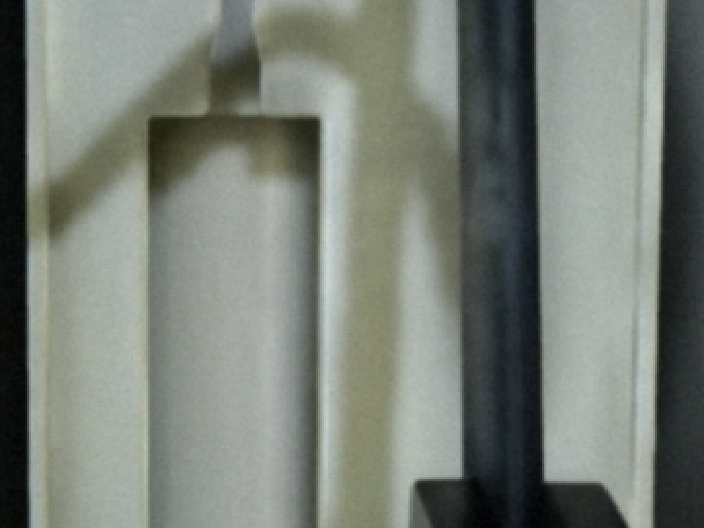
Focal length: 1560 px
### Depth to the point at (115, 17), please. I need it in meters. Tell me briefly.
The depth of the point at (115, 17) is 0.224 m.

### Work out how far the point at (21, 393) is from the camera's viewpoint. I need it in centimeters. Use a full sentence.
The camera is separated from the point at (21, 393) by 24.5 cm.

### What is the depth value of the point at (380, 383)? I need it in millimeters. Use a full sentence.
From where the picture was taken, the point at (380, 383) is about 235 mm away.

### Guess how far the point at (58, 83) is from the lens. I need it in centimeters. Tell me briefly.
The point at (58, 83) sits 22.4 cm from the camera.

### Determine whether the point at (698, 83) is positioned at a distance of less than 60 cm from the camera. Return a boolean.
True

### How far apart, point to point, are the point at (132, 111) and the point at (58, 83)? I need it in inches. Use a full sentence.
A straight line from the point at (132, 111) to the point at (58, 83) would be 0.5 in long.

